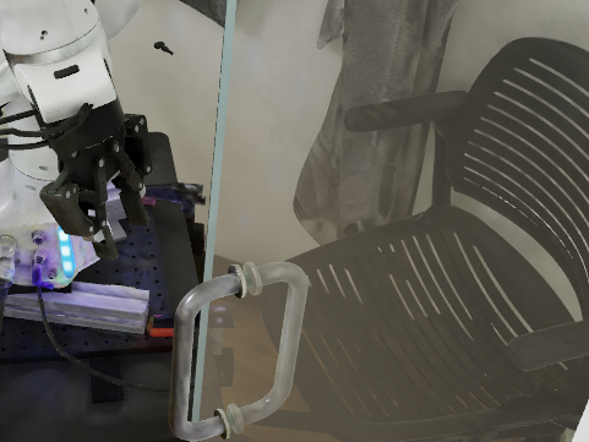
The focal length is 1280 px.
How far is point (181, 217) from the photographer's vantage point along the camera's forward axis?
1818 millimetres

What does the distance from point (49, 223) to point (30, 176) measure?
2.52 inches

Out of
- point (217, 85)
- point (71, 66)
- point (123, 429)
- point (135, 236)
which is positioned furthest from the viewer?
point (217, 85)

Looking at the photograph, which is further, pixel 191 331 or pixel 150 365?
pixel 150 365

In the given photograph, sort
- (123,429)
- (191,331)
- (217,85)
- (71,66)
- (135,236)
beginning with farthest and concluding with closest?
(217,85), (135,236), (123,429), (191,331), (71,66)

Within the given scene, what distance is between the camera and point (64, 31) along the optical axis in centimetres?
106.5

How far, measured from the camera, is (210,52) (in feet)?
7.696

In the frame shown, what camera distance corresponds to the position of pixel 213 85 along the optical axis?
7.844 feet

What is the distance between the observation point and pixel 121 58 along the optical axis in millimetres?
2428

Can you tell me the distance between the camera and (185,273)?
173.3 centimetres

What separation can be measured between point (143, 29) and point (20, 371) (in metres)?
0.963

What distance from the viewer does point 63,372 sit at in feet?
5.179

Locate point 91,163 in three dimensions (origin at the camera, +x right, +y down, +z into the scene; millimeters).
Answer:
(-184, -52, 1153)

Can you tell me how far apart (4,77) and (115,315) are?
51.2 cm

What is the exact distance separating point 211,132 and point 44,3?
55.98 inches

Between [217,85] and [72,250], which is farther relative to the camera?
[217,85]

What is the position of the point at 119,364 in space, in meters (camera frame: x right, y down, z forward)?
(-0.219, 0.179, 1.595)

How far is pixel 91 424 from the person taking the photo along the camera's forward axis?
1.524m

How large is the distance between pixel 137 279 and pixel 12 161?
0.850 ft

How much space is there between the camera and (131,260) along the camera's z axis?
67.84 inches

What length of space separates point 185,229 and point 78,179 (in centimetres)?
65.8

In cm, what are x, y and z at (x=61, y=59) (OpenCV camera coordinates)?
(-19.5, -13.6, 107.1)

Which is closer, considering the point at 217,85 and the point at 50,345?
the point at 50,345
